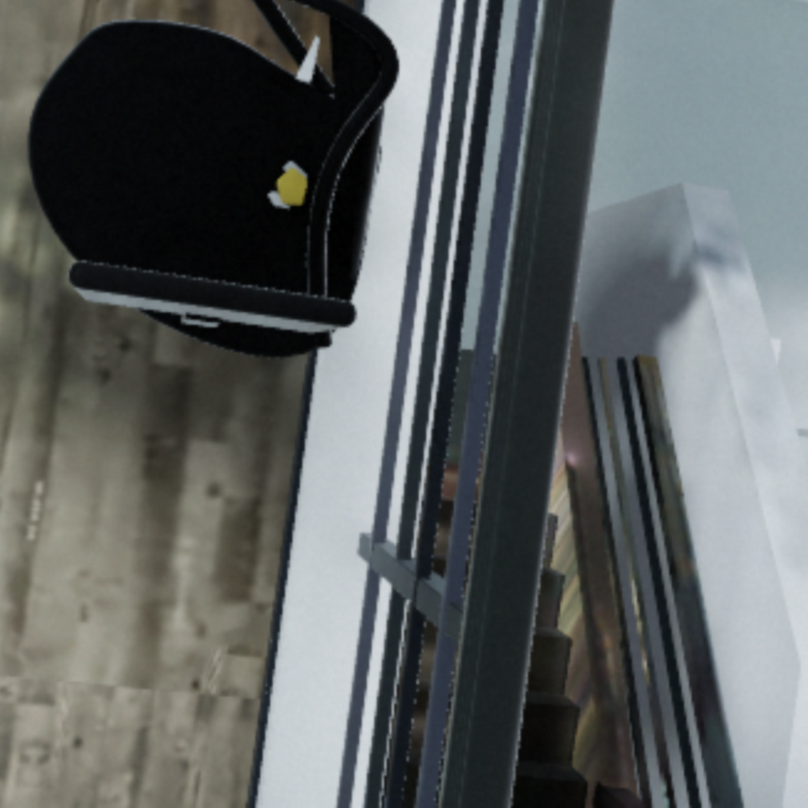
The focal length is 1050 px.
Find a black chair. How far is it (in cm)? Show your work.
Pixel: (192, 179)
Edge pixels: (32, 113), (376, 173)
Apparent size = sqrt((376 - 32)**2 + (173 - 113)**2) = 349 px
Actual size ~ 62.5 cm
Distance = focal length * actual size / apparent size = 1050 * 62.5 / 349 = 188.0 cm
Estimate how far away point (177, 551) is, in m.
2.37
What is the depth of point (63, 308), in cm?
232.8
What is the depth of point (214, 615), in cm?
237.7
